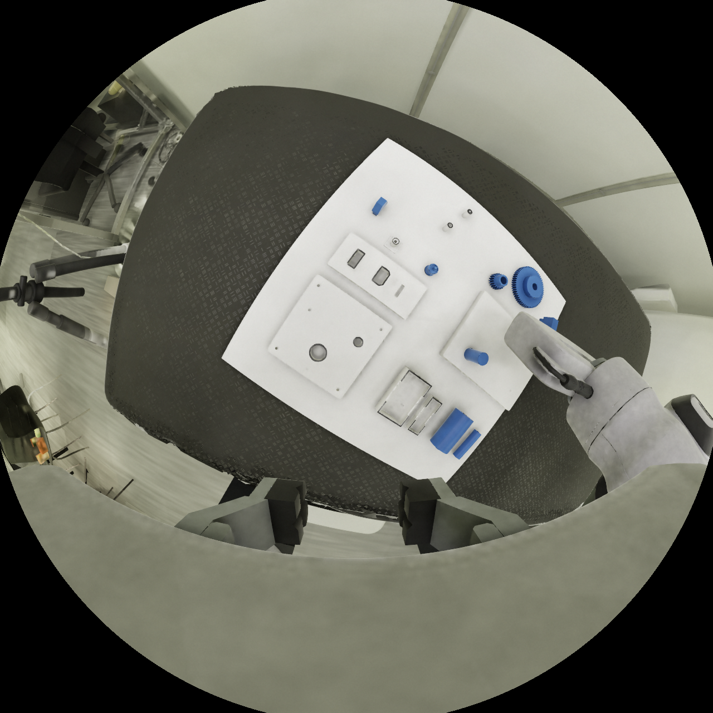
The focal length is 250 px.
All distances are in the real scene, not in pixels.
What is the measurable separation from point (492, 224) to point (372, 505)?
1.553 feet

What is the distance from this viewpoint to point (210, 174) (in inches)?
10.19

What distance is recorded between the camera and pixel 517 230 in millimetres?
303

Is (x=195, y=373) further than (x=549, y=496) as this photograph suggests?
No

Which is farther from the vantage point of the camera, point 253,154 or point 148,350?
point 148,350

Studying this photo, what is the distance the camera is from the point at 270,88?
23.0cm

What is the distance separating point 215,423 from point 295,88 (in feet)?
1.807

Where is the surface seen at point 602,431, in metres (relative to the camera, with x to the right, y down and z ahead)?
(0.194, 0.059, 0.125)

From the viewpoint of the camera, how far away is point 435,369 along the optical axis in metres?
0.321

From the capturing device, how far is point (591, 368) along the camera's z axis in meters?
0.153

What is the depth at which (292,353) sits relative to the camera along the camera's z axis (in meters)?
0.297

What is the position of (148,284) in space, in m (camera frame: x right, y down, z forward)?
(-0.312, -0.108, 0.279)

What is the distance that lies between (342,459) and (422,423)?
125 mm

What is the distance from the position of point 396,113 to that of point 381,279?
283 millimetres

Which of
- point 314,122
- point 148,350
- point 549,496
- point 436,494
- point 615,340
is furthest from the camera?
point 549,496

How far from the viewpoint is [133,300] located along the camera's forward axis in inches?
11.04

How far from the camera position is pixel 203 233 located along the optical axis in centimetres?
27.6
